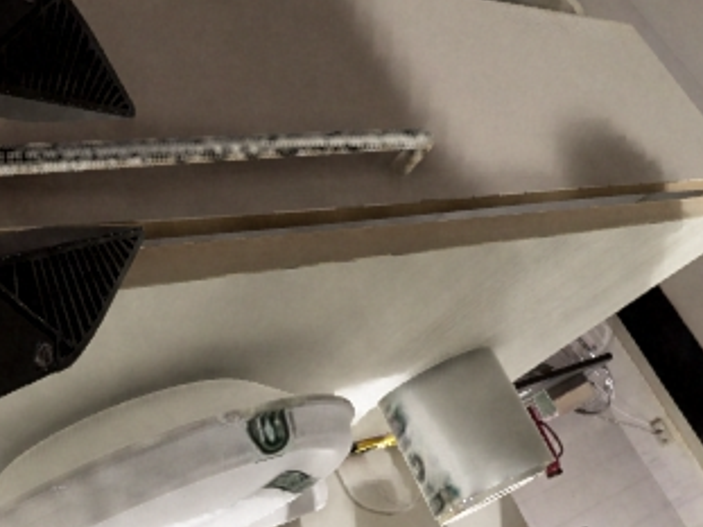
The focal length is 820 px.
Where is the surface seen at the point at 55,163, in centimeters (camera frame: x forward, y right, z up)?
(23.5, -8.7, 2.9)

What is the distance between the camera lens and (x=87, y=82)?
17.3cm

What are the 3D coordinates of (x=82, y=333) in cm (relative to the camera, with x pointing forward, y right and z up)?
(16.8, -5.5, -1.4)

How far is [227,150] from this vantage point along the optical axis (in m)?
0.274

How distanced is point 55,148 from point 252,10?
166 mm

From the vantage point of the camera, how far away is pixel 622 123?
516 millimetres

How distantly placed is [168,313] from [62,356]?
0.130 m

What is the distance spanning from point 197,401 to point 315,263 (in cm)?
8.2

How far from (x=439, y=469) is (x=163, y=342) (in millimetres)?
284

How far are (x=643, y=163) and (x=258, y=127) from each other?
0.898 feet

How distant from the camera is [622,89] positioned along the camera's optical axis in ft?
1.795

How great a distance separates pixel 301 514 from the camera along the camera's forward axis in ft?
2.160

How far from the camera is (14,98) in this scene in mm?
146

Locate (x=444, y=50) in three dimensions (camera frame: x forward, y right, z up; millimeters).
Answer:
(448, 51, 119)

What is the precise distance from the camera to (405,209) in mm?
360

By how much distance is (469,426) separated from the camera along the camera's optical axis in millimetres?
542

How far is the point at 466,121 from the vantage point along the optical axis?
1.374 feet

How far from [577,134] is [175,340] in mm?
275
